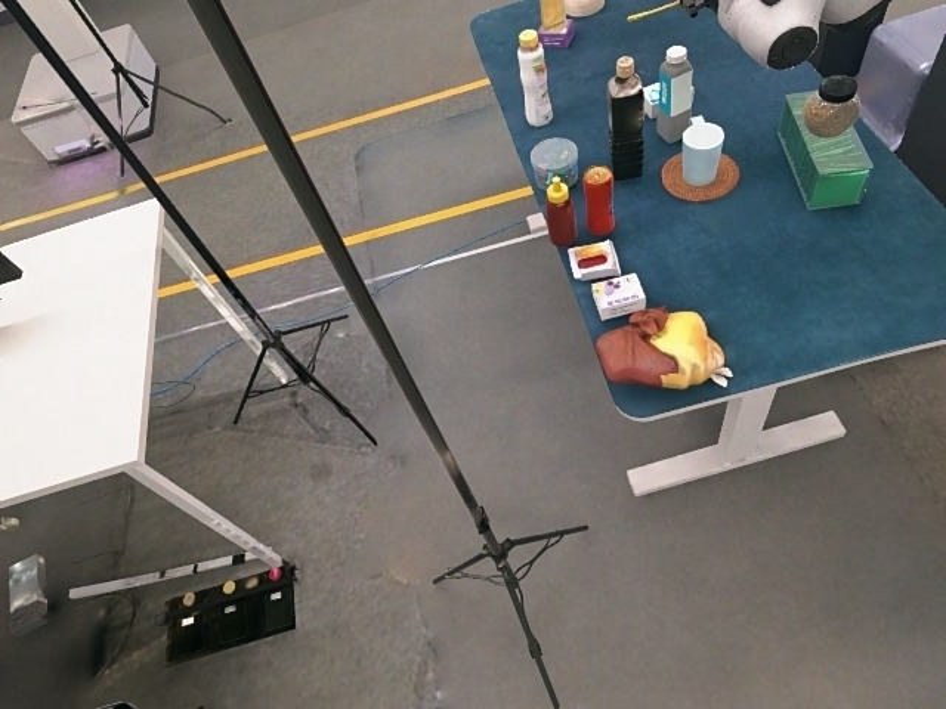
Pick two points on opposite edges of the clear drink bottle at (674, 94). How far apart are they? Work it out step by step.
Actual span: about 17.1 cm
Opposite edges: (673, 141), (675, 63)
Span in the image = sqrt((675 - 673)^2 + (141 - 63)^2) = 78 px
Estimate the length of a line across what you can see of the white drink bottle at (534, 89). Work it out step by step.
Actual span: about 19.0 cm
Opposite edges: (529, 47), (540, 125)
Span in the image = sqrt((540 - 529)^2 + (125 - 47)^2) = 79 px
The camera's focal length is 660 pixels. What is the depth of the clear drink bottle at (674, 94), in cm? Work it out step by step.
Distance from the camera = focal length * actual span / span in the image = 660 * 17.1 / 78 = 144.7 cm
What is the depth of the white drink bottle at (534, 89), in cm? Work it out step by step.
Distance from the camera = focal length * actual span / span in the image = 660 * 19.0 / 79 = 158.7 cm
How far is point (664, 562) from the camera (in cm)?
168.0
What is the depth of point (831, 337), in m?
1.14
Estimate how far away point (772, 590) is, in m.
1.59
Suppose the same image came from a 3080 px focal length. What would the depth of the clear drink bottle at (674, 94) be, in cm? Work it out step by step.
Distance from the camera = focal length * actual span / span in the image = 3080 * 17.1 / 78 = 675.2 cm
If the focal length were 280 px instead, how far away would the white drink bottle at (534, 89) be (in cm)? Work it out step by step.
Distance from the camera = focal length * actual span / span in the image = 280 * 19.0 / 79 = 67.3 cm
